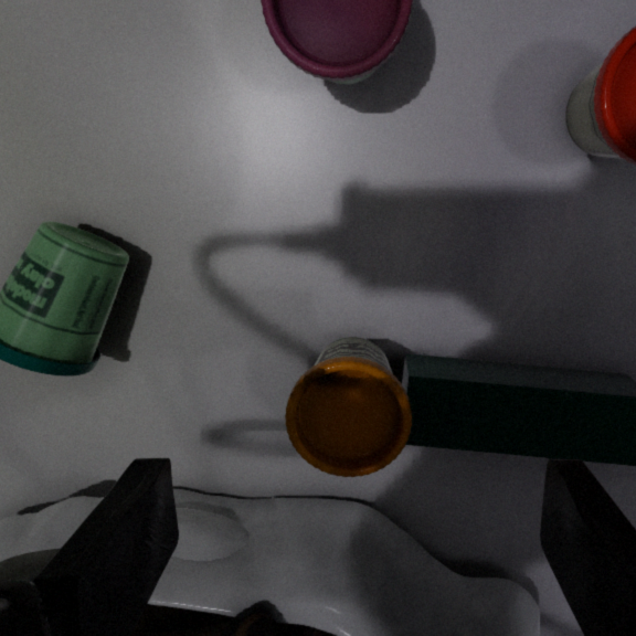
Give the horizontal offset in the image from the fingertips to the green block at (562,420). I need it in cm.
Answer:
8.8 cm right, more or less.
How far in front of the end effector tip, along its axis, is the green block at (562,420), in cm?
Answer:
10.4 cm in the pointing direction.
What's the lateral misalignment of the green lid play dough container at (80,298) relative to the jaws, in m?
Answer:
For the green lid play dough container at (80,298): 0.120 m left.
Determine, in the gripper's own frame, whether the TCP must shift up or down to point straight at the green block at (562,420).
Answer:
For pointing at the green block at (562,420), the required vertical shift in the gripper frame is down.
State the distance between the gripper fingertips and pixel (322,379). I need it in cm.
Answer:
About 9.3 cm from pixel (322,379).
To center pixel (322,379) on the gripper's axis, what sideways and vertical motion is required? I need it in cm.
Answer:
The sideways and vertical offset from the gripper's axis to pixel (322,379) is 1.7 cm left and 1.3 cm down.
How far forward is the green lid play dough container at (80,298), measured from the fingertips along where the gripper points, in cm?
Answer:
It's 10.6 cm.
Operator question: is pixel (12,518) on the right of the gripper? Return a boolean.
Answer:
false
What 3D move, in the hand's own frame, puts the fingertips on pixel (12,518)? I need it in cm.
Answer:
Using the gripper's own axes, the move from the fingertips to pixel (12,518) is 18.2 cm left, 10.5 cm down and 12.6 cm forward.
